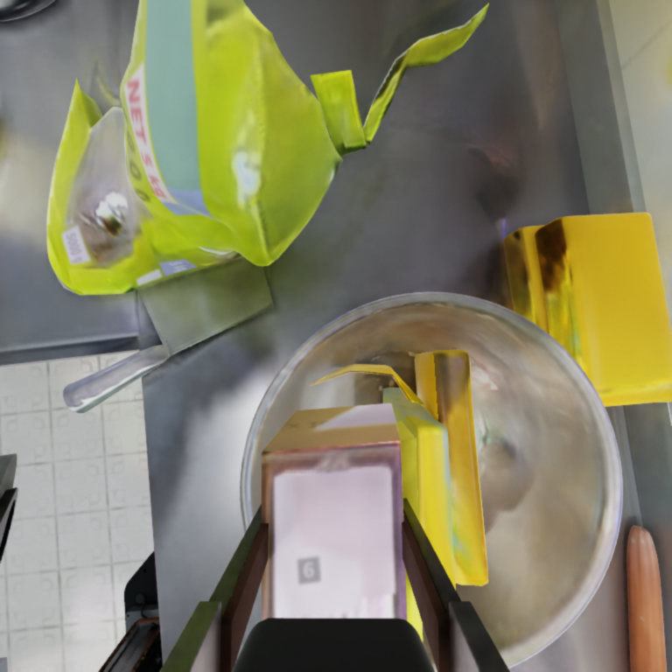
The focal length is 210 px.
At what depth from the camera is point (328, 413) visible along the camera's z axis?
5.09 inches

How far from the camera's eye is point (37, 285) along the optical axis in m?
0.276

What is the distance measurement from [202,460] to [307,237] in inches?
12.24

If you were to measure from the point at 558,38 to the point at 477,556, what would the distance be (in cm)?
61.4

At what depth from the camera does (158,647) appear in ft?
2.078

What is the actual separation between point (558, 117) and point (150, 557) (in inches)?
55.77

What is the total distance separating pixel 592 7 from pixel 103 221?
24.07 inches

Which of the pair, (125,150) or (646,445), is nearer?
(125,150)

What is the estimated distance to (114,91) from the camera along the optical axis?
0.287 metres

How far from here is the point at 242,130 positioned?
12.0 centimetres

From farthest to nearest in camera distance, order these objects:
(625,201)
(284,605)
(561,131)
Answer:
(561,131) → (625,201) → (284,605)

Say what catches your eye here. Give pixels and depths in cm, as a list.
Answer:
- metal cleaver (176,300): 27.1 cm
- long brown wooden rolling pin (643,655): 23.8 cm
- yellow pack (439,374): 18.1 cm
- yellow-green plastic bag (232,121): 11.6 cm

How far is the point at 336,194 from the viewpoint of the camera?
0.918ft

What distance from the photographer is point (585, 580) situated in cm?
16.5

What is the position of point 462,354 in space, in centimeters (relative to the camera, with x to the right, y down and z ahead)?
(10.5, 1.6, 17.7)

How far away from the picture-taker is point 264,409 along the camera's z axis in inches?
6.49

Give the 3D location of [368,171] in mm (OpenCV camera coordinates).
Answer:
(43, -217, 281)

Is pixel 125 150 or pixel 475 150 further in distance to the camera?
pixel 475 150
